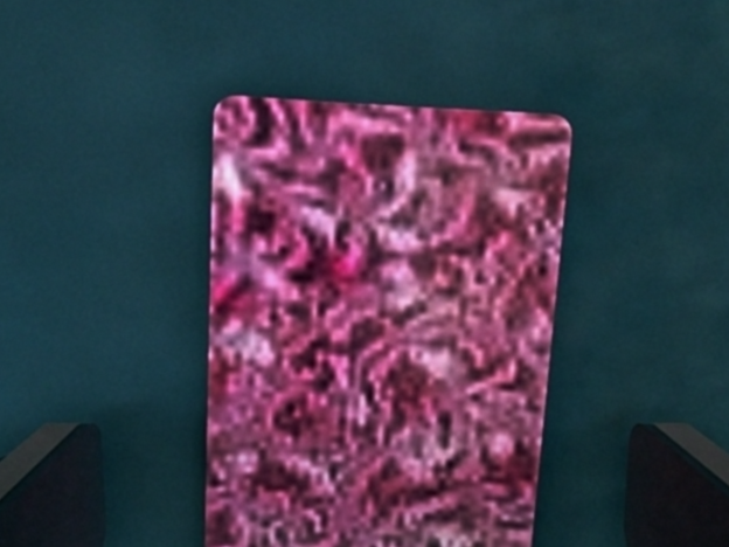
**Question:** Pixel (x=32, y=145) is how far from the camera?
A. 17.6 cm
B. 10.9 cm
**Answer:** B. 10.9 cm

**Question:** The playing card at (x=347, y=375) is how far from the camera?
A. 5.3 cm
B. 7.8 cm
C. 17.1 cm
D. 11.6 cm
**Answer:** D. 11.6 cm

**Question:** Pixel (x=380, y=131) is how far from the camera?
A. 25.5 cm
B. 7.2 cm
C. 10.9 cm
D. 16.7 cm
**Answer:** C. 10.9 cm

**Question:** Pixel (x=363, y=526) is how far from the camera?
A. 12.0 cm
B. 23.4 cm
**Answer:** A. 12.0 cm

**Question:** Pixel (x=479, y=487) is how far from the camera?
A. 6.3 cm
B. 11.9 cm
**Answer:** B. 11.9 cm

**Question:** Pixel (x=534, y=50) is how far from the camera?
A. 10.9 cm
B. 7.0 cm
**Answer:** A. 10.9 cm

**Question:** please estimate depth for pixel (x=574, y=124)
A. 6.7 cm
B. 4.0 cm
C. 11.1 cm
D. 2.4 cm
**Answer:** C. 11.1 cm

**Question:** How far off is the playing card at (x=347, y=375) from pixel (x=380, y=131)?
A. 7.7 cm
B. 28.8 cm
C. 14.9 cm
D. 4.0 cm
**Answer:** D. 4.0 cm

